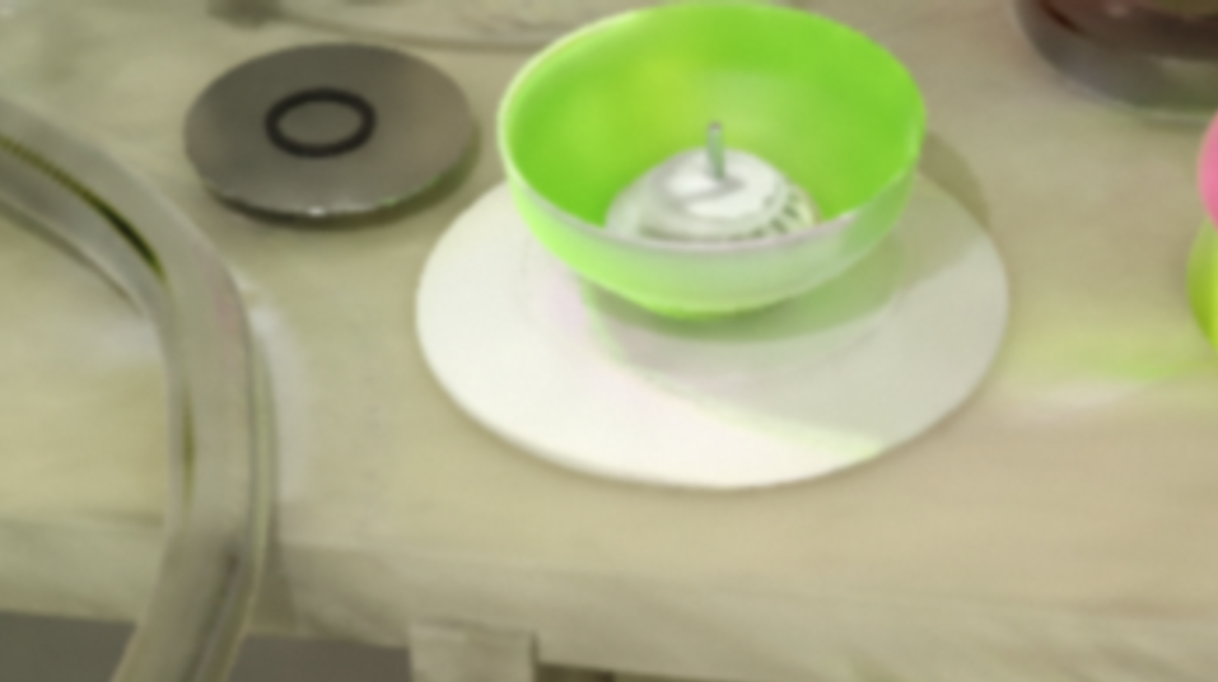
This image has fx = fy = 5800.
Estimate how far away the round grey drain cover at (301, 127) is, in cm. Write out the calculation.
True span ≈ 11.4 cm
Edge pixels: (182, 127), (472, 127)
Span in the image = 472 − 182 = 290 px
Distance from the camera = focal length × true span ÷ span in the image = 5800 × 11.4 ÷ 290 = 228.0 cm
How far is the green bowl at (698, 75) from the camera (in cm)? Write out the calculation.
True span ≈ 15.4 cm
Edge pixels: (504, 160), (916, 160)
Span in the image = 916 − 504 = 412 px
Distance from the camera = focal length × true span ÷ span in the image = 5800 × 15.4 ÷ 412 = 216.8 cm
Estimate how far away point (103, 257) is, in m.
2.20
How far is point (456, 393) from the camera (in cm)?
216.3
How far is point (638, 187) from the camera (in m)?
2.19
